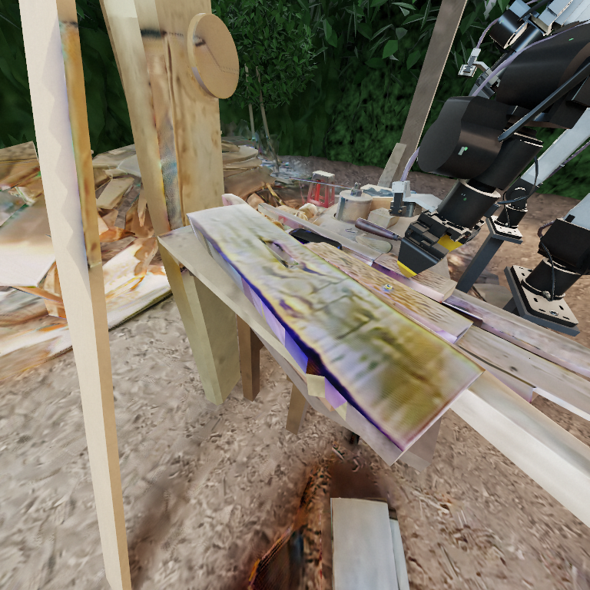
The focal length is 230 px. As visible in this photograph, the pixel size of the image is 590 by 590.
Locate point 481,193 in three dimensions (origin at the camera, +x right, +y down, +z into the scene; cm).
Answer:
(23.5, -12.7, 29.3)

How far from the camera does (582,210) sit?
0.38 metres

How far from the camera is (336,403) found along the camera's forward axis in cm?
18.9

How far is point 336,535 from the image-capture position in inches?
26.45

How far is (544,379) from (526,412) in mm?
105

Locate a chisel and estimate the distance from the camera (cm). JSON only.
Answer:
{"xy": [372, 228], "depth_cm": 64.9}

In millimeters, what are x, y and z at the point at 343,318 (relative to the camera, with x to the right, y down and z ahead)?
(48, 23, 228)

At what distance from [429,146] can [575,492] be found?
1.102 feet

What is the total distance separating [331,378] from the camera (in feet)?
0.59

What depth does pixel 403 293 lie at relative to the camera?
0.33 metres

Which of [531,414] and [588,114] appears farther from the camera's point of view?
[588,114]

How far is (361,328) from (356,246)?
357mm

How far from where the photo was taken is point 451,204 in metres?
0.32

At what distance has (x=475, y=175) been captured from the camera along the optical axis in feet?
0.90

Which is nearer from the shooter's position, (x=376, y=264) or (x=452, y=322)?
(x=452, y=322)

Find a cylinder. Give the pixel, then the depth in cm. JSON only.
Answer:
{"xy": [352, 200], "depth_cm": 68.0}

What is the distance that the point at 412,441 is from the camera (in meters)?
0.15

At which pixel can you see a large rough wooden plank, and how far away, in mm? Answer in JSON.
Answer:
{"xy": [349, 328], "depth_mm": 218}

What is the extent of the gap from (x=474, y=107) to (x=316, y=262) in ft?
0.72

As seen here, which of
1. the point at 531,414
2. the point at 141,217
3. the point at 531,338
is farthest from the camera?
the point at 141,217

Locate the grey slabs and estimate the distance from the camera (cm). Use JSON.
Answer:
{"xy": [373, 560], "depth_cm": 64.8}
